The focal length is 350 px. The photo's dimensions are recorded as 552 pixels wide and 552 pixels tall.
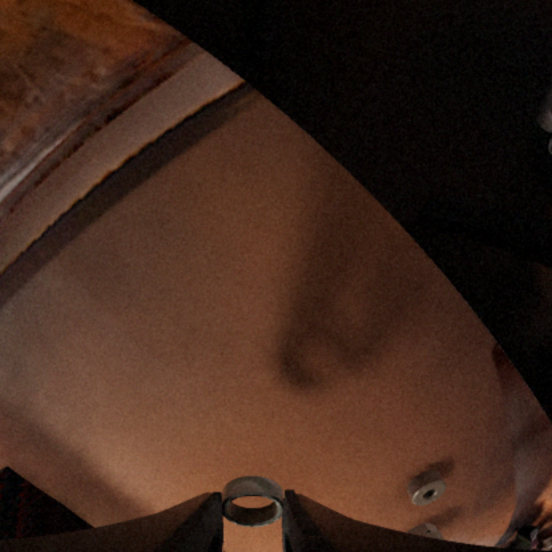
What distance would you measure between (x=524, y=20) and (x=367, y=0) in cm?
59.3

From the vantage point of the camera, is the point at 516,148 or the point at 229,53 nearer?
the point at 229,53

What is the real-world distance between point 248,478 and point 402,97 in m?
0.945

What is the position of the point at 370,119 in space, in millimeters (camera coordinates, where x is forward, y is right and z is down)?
(805, 246, -399)

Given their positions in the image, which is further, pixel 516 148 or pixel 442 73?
pixel 516 148

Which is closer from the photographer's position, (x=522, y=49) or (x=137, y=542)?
(x=137, y=542)

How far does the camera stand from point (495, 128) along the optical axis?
82.1 centimetres

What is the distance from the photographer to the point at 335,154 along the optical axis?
32.51 inches

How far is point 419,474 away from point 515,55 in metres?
1.220

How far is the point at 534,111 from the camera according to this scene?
2.651 ft

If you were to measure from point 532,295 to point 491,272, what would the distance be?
237 mm

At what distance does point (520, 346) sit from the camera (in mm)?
1028

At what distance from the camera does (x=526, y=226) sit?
19.04 inches

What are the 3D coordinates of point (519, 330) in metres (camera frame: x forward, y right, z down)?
(1.008, 0.859, 0.196)

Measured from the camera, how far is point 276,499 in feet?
0.258

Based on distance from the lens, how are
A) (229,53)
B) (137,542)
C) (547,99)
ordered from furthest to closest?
1. (547,99)
2. (229,53)
3. (137,542)

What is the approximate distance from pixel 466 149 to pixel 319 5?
0.559 metres

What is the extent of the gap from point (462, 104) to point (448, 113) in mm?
59

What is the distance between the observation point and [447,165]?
0.846 metres

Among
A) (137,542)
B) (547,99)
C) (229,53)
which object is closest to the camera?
(137,542)

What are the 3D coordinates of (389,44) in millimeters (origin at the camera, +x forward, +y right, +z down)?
(749, 310, -612)

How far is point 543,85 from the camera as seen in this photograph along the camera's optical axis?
2.573 feet

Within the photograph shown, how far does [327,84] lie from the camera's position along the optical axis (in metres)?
0.775
